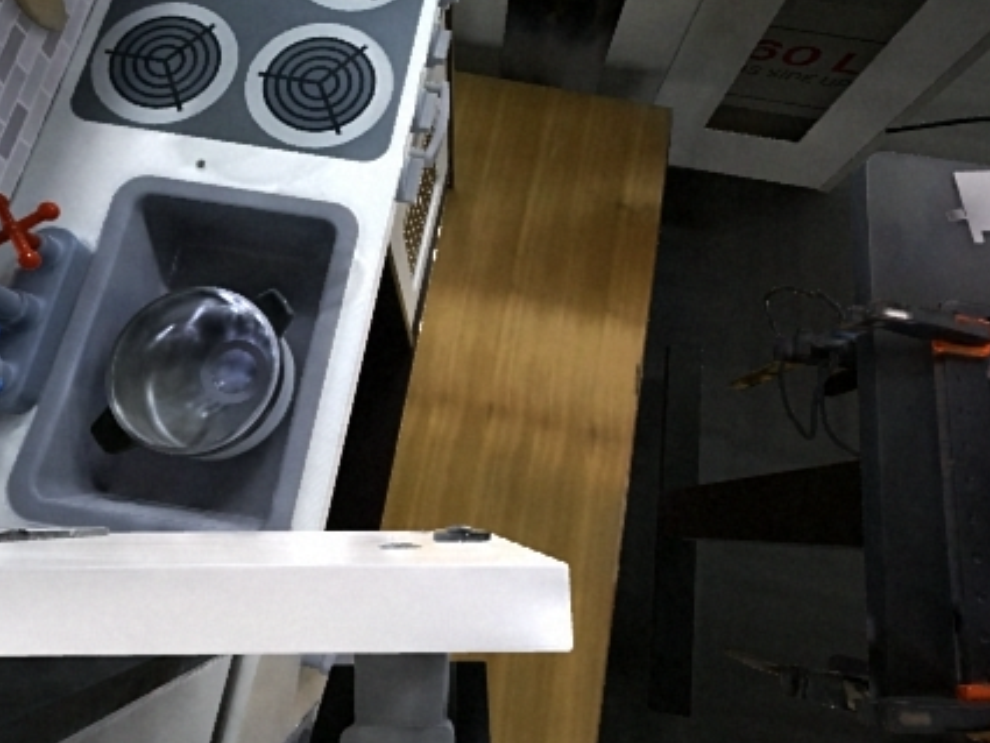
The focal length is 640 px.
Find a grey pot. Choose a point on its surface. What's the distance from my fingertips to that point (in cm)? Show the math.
Where the fingertips would meet: at (410, 704), depth: about 11.8 cm
Grey pot: at (145, 376), depth: about 49.6 cm
Forward = object depth - fingertip depth = 49.6 - 11.8 = 37.8 cm
Right of the fingertips: about -23.3 cm
Down from the fingertips: about -3.1 cm
Total distance = sqrt(forward^2 + right^2 + down^2) = sqrt(37.8^2 + (-23.3)^2 + (-3.1)^2) = 44.5 cm
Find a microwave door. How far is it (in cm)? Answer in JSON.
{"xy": [439, 609], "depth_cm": 6.7}
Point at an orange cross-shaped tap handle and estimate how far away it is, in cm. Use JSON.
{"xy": [45, 213], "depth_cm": 40.4}
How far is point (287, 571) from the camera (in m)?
0.07
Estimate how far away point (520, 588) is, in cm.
6.7
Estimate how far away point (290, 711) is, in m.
0.43
